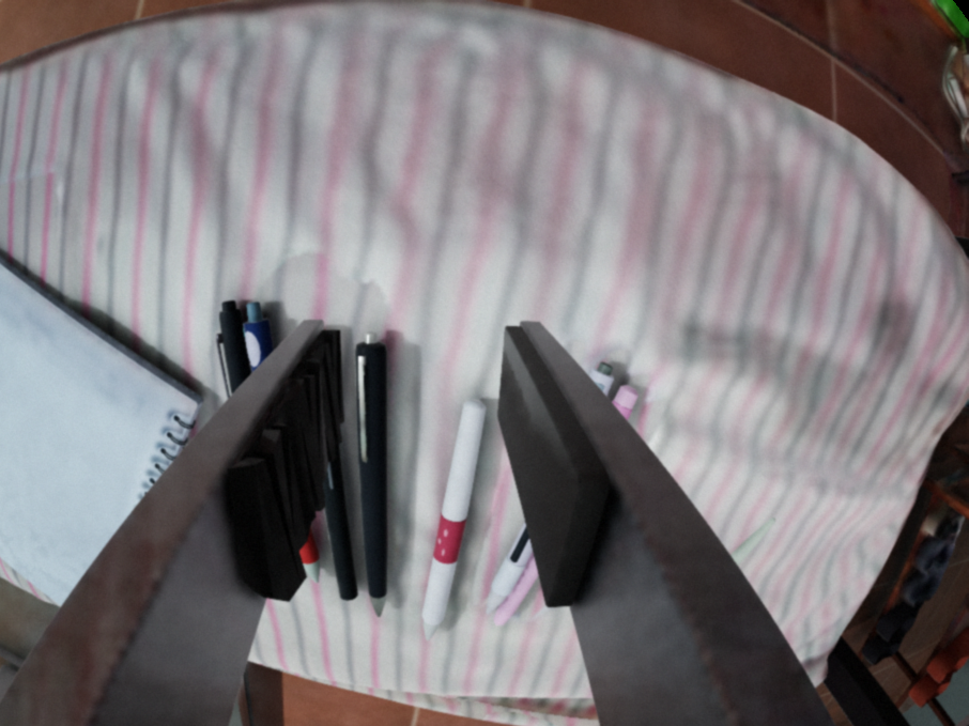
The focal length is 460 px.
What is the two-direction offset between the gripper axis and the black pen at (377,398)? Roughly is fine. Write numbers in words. two centimetres left / four centimetres down
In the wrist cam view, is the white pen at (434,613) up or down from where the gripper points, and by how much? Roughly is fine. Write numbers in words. sixteen centimetres down
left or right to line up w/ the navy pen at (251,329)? left
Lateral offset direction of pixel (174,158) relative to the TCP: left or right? left
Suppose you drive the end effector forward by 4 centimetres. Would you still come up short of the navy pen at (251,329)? yep
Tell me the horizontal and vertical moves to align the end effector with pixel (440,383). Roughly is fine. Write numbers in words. one centimetre right / four centimetres down
